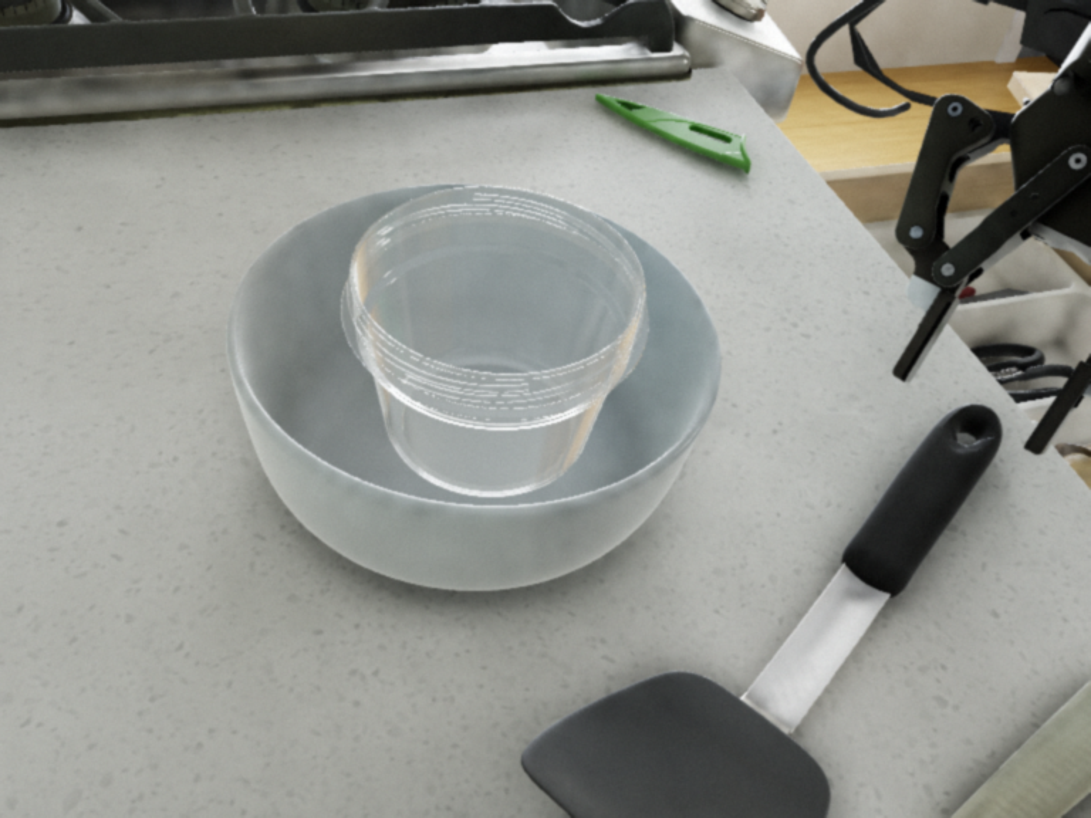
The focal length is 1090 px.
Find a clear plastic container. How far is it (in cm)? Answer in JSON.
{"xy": [506, 340], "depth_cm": 46.2}
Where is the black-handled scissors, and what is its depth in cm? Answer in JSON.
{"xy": [1024, 364], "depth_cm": 72.3}
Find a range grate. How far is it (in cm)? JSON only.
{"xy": [262, 33], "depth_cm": 58.0}
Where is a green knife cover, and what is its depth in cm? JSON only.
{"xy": [708, 146], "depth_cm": 61.1}
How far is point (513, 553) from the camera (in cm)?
35.2
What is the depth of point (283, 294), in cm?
42.2
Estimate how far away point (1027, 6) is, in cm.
47.8
